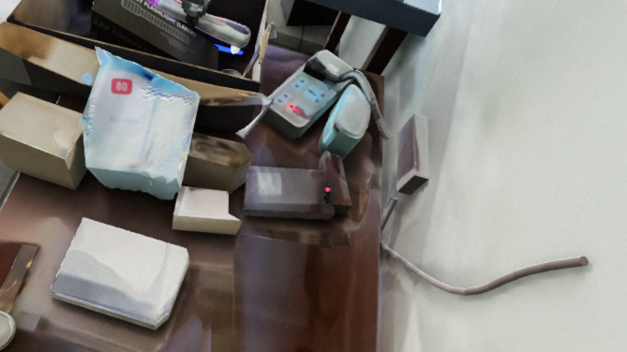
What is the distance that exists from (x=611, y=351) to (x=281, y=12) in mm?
1459

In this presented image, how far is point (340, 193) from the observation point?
2.149 feet

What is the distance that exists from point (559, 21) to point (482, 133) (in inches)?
5.42

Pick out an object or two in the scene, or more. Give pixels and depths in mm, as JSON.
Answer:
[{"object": "beige carton", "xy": [31, 138], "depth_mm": 483}, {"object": "blue wipes pack", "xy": [134, 147], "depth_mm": 520}]

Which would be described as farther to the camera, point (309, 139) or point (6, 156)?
point (309, 139)

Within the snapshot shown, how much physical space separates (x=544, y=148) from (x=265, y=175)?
35.7cm

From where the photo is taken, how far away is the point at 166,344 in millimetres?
499

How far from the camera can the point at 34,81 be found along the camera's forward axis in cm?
60.2

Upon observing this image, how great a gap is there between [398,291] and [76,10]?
0.690m

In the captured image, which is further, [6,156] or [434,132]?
[434,132]

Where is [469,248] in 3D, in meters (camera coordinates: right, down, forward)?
(0.175, 0.084, 0.510)

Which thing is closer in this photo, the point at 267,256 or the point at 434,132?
the point at 267,256

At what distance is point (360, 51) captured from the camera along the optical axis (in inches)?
49.23

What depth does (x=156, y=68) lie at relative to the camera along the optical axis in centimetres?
57.4

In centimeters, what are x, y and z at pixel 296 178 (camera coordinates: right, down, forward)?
(-2.9, 0.4, 65.6)

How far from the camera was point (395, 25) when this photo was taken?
79.6cm

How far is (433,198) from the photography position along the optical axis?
62.0 cm

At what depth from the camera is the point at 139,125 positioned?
0.520m
